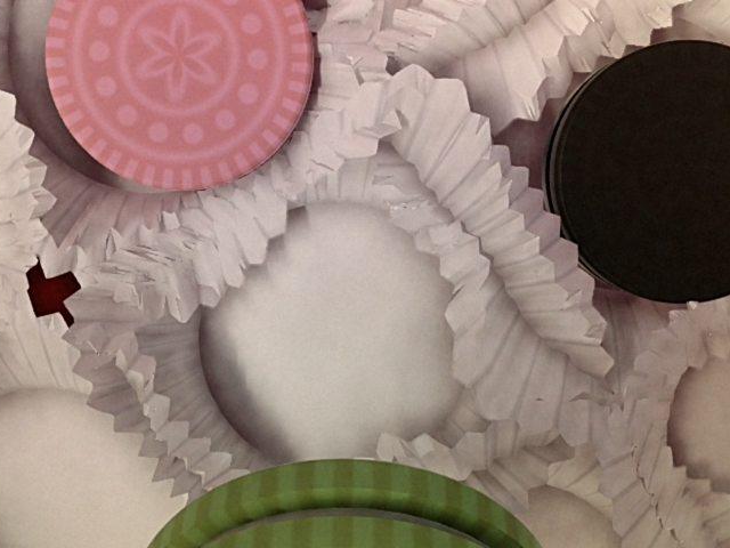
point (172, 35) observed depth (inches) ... 6
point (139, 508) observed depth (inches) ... 7
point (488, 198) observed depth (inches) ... 6
